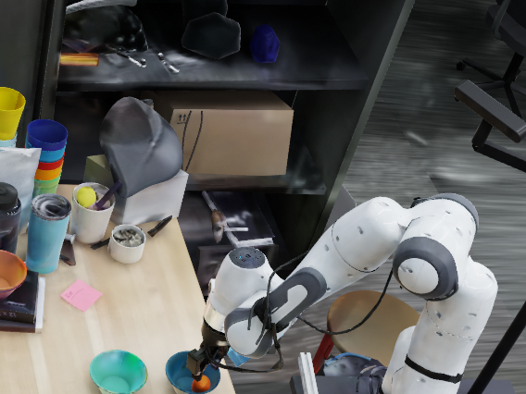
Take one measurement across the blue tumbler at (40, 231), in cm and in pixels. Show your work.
True size: about 8.1 cm
Edge pixels: (27, 229), (64, 237)
Size in pixels = sqrt((64 - 27)^2 + (237 - 229)^2) = 38 px
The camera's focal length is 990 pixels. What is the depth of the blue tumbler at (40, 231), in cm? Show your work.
Distance = focal length * true size / size in pixels = 990 * 8.1 / 38 = 211.0 cm
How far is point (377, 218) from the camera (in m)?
1.640
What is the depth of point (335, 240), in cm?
169.1
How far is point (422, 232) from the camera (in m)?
1.599
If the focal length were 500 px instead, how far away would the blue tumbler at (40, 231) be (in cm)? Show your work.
Distance = focal length * true size / size in pixels = 500 * 8.1 / 38 = 106.6 cm
